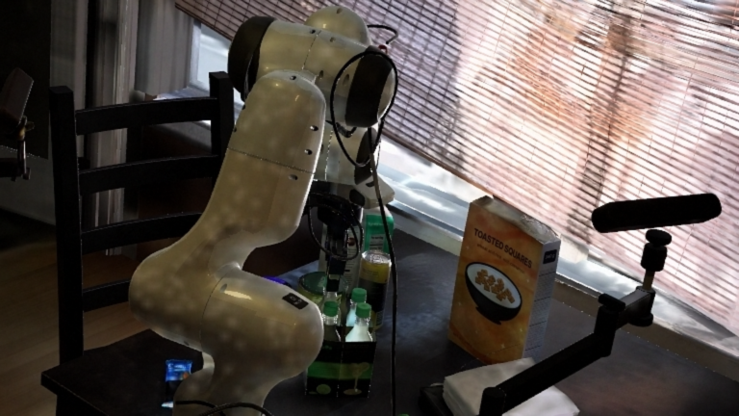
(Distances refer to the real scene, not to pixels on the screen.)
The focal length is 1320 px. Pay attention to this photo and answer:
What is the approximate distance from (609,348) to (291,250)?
2469 mm

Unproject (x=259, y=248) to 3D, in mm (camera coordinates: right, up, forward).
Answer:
(-325, -121, 3912)

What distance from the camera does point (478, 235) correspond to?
7.840 ft

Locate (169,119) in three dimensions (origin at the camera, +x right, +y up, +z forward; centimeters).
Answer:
(-42.9, 18.9, 284.5)

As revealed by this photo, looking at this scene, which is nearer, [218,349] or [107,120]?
[218,349]

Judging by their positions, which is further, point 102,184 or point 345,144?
point 102,184

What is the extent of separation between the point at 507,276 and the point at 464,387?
9.98 inches

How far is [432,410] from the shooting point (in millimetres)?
2215

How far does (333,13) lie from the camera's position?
5.721 feet

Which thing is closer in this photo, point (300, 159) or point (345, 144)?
point (300, 159)

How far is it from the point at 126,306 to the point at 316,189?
6.369 feet

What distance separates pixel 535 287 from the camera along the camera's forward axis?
7.523 feet

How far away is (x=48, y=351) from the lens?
3694mm

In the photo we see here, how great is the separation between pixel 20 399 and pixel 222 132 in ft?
3.453

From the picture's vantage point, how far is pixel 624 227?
1474 millimetres

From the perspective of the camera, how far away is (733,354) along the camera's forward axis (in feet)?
10.051

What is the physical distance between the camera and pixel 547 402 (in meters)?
2.158

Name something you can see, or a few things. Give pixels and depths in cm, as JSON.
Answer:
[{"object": "orange cereal box", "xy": [509, 247], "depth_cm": 233.7}, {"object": "ladder back chair", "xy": [88, 183], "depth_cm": 275.6}, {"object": "green capped bottle", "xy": [358, 327], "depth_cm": 223.1}]
